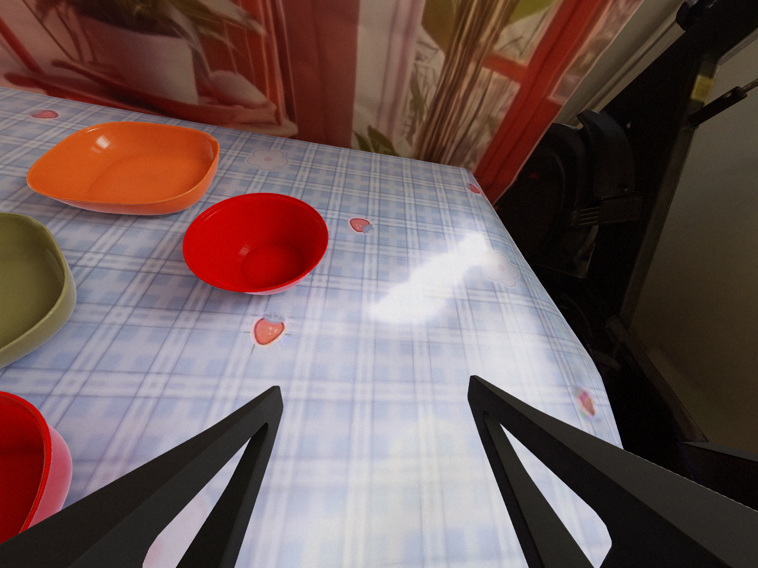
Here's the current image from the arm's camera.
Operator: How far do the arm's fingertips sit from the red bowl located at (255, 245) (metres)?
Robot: Something like 0.200 m.
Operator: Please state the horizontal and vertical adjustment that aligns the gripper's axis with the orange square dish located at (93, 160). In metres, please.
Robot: About 0.316 m left and 0.136 m up.
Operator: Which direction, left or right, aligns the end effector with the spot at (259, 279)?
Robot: Left.
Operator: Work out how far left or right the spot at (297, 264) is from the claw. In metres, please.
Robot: 0.078 m left, approximately.
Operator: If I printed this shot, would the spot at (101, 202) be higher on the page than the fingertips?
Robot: Yes.
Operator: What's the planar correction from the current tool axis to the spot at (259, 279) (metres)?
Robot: You'd move 0.109 m left and 0.018 m up.
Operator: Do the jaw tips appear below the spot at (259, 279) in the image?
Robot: Yes.
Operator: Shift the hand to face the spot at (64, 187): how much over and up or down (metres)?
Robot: Just 0.311 m left and 0.103 m up.
